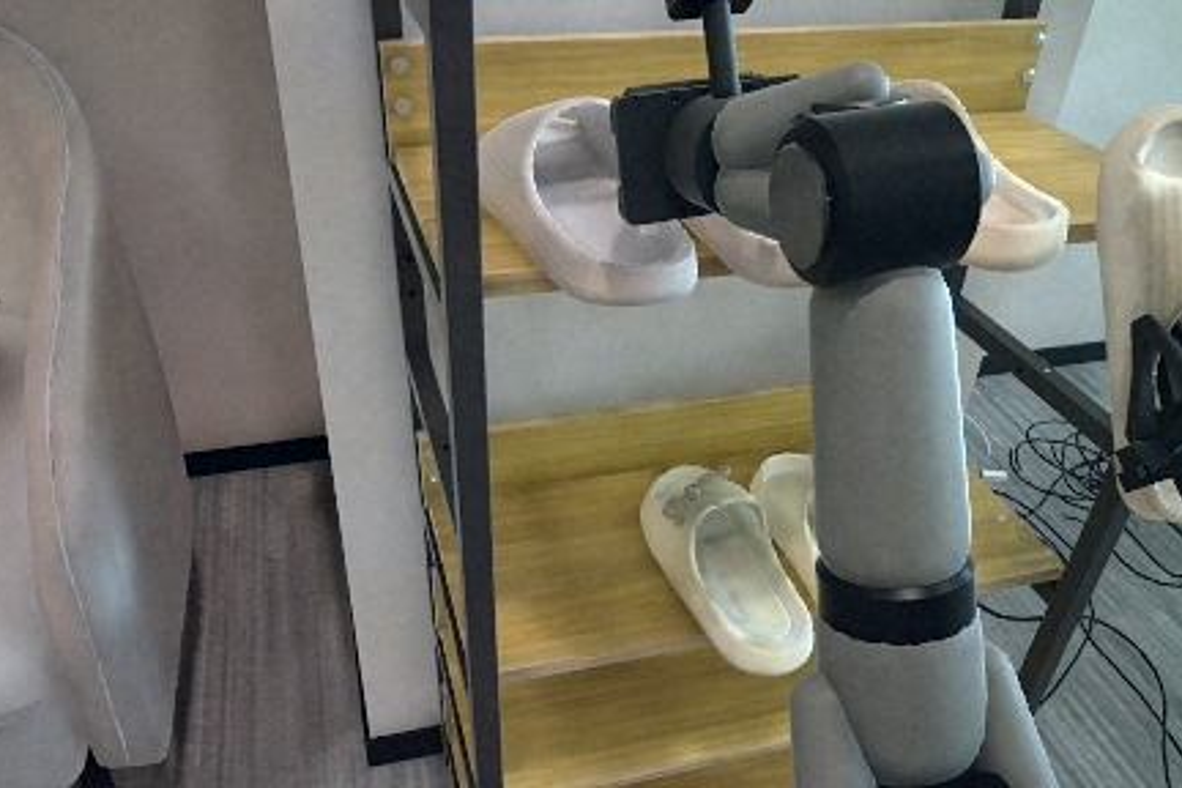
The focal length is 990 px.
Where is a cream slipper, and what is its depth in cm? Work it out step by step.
Location: (745, 578)
Endpoints: (678, 596), (773, 548)
Apparent size = √((773 - 678)² + (596 - 548)²) = 106 px
Physical size ≈ 9.7 cm
Distance = focal length · physical size / apparent size = 990 · 9.7 / 106 = 90.6 cm
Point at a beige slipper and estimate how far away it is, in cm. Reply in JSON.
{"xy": [1161, 253], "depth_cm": 62.0}
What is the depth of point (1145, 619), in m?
1.56
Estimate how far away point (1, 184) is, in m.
1.29
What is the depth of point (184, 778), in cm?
126.7
